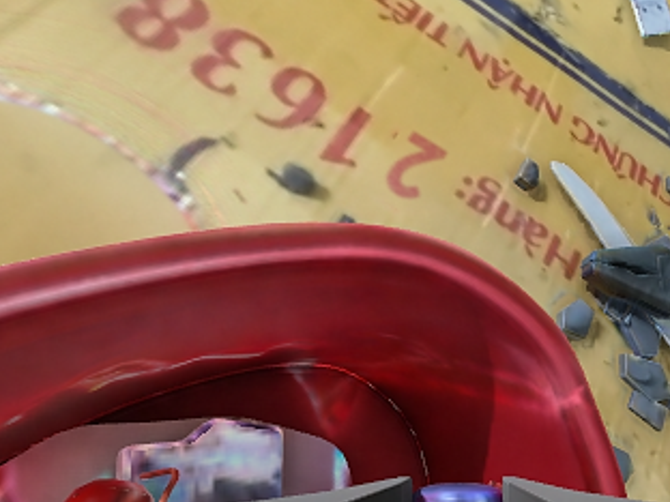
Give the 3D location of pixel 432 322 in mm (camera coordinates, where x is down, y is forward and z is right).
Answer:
(19, 129, 26)

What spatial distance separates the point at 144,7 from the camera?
0.740ft

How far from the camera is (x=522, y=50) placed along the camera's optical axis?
0.869 ft

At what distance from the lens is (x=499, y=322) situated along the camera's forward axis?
112mm

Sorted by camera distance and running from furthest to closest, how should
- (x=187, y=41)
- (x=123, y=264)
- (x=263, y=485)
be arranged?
(x=187, y=41)
(x=263, y=485)
(x=123, y=264)

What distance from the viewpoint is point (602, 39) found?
285 mm

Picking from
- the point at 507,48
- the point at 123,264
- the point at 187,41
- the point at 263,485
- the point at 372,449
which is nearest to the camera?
the point at 123,264

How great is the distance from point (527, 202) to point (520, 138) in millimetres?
35

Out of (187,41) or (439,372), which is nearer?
(439,372)

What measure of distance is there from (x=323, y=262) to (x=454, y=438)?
0.081m

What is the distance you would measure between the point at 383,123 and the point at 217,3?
0.260ft

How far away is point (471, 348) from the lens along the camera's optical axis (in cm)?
12.6

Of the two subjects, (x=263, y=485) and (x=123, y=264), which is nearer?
(x=123, y=264)

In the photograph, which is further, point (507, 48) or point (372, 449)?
point (507, 48)

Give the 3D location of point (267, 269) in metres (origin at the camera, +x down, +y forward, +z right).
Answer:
(0.004, 0.106, -0.011)

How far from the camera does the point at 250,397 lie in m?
0.171

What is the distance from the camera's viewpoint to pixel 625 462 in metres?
0.182

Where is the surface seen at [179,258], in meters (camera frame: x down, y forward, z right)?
(0.002, 0.101, -0.025)

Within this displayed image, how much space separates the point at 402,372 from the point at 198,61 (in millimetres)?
145

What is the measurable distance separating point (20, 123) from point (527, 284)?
0.188m

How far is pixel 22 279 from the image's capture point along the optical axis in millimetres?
96

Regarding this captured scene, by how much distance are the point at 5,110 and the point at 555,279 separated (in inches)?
8.13

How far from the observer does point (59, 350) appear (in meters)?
0.113
